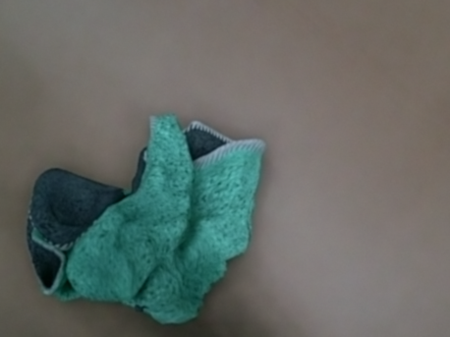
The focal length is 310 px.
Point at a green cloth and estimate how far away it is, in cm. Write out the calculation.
Pixel: (200, 185)
Endpoints: (33, 188), (250, 237)
Apparent span = √((250 − 33)² + (237 − 188)²) = 222 px
Actual span ≈ 13.8 cm
Distance from the camera = focal length × actual span / apparent span = 310 × 13.8 / 222 = 19.3 cm
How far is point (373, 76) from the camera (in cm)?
21.6
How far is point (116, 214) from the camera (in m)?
0.164
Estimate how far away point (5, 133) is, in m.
0.210
